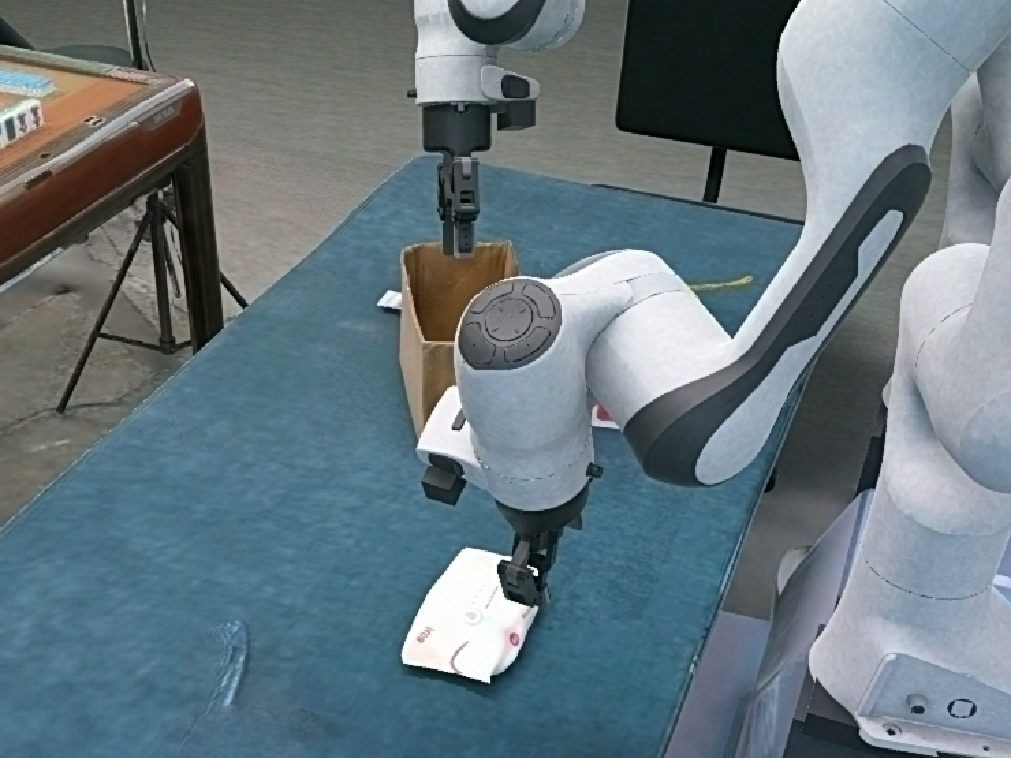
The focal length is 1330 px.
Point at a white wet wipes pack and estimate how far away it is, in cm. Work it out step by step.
Position in the image: (466, 618)
Edge pixels: (426, 596), (524, 640)
Span in the image = sqrt((524 - 426)^2 + (640 - 596)^2) = 107 px
True span ≈ 10.5 cm
Distance = focal length * true span / span in the image = 1330 * 10.5 / 107 = 130.5 cm
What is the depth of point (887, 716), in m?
1.155
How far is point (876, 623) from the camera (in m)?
1.125
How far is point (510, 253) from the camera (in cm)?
156.9
